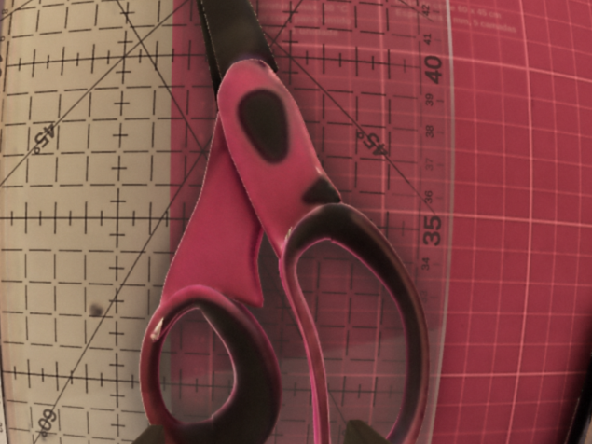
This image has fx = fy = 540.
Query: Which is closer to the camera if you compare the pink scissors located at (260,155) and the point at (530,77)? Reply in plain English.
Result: Looking at the pink scissors located at (260,155) and the point at (530,77), what sits nearer the lens is the pink scissors located at (260,155).
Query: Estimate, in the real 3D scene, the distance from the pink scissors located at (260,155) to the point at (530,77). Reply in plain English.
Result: A string stretched from the pink scissors located at (260,155) to the point at (530,77) would measure 96 mm.
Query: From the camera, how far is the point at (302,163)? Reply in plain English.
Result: The point at (302,163) is at a depth of 141 mm.
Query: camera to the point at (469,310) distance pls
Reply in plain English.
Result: The distance from the camera to the point at (469,310) is 162 mm.
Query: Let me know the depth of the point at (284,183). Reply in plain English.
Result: Measured from the camera, the point at (284,183) is 140 mm away.
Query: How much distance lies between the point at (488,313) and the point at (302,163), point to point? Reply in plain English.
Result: Straight-line distance, the point at (488,313) to the point at (302,163): 77 mm.
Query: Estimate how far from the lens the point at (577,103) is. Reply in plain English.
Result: The distance between the lens and the point at (577,103) is 166 mm.
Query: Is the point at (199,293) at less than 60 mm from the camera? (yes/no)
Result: no
